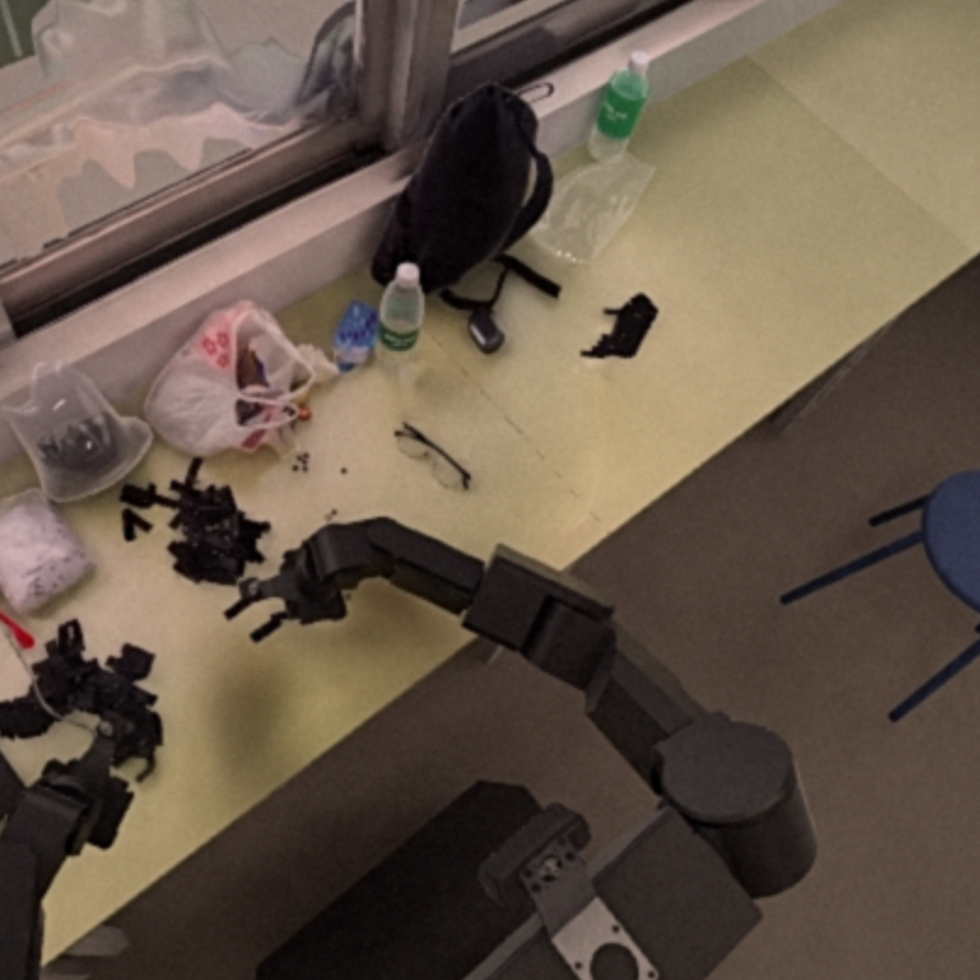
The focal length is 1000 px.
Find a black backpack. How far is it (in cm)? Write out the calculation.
Position in the image: (491, 162)
Edges: (454, 102), (467, 309)
Size in pixels = sqrt((467 - 454)**2 + (309 - 102)**2) = 207 px
True size ~ 33.4 cm
Depth = focal length * true size / size in pixels = 1000 * 33.4 / 207 = 161.4 cm
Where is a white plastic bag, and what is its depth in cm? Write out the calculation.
Position in the image: (242, 381)
Edges: (183, 347), (297, 448)
Size in pixels = sqrt((297 - 183)**2 + (448 - 347)**2) = 152 px
True size ~ 22.6 cm
Depth = focal length * true size / size in pixels = 1000 * 22.6 / 152 = 148.7 cm
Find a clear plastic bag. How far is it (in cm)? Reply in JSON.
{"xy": [583, 232], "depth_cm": 175.6}
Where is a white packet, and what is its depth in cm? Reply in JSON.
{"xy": [40, 544], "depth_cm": 135.9}
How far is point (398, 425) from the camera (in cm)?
156.5
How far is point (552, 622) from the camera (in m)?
1.22
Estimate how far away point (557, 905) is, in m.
0.79
